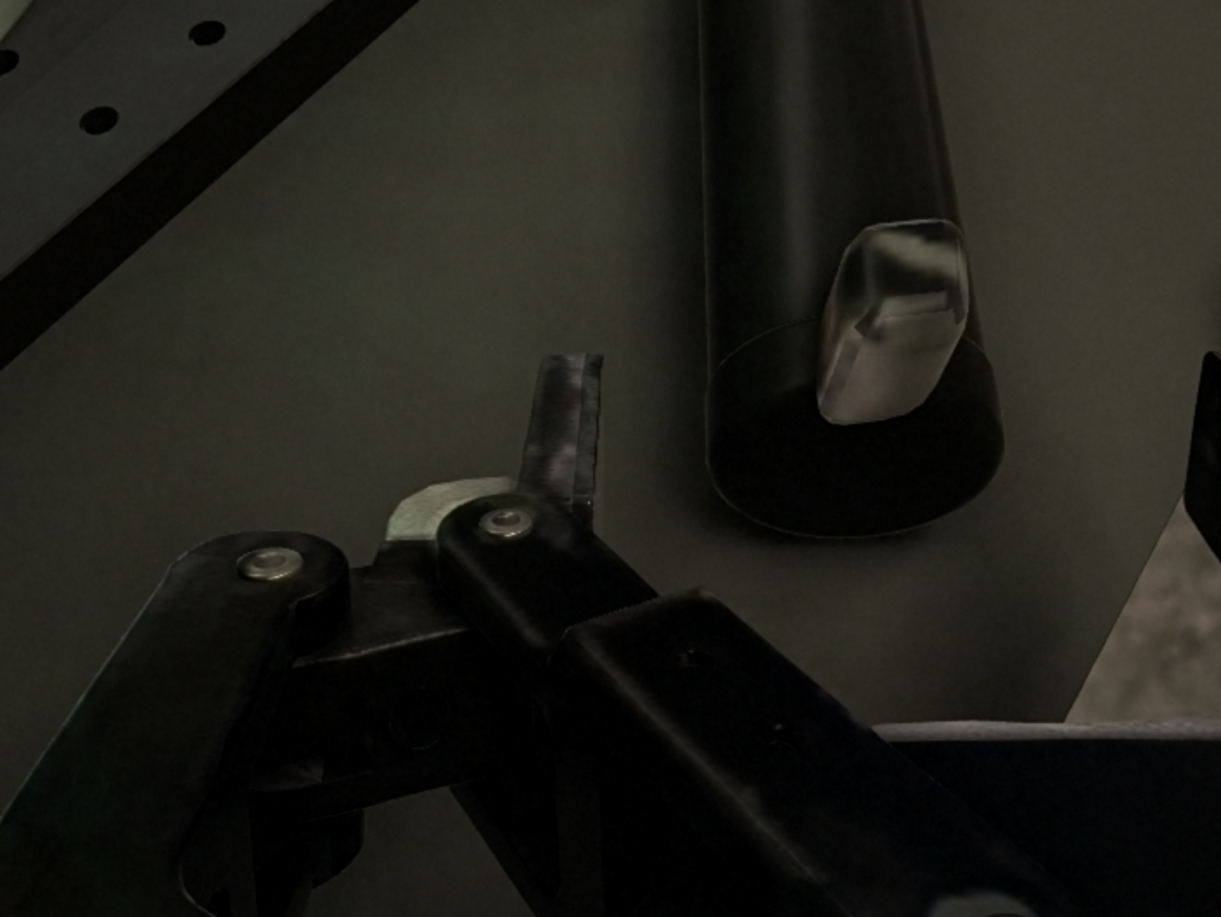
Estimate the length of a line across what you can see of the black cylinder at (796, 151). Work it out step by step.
Actual span ≈ 3.8 cm
Opposite edges: (702, 154), (949, 147)
Span in pixels = √((949 − 702)² + (154 − 147)²) = 247 px
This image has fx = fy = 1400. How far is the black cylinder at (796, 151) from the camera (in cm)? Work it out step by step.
Depth = focal length × actual span / span in pixels = 1400 × 3.8 / 247 = 21.5 cm
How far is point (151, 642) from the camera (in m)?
0.101
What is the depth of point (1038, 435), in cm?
21.6
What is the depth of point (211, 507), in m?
0.211
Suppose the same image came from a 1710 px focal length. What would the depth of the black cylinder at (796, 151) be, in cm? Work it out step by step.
Depth = focal length × actual span / span in pixels = 1710 × 3.8 / 247 = 26.3 cm
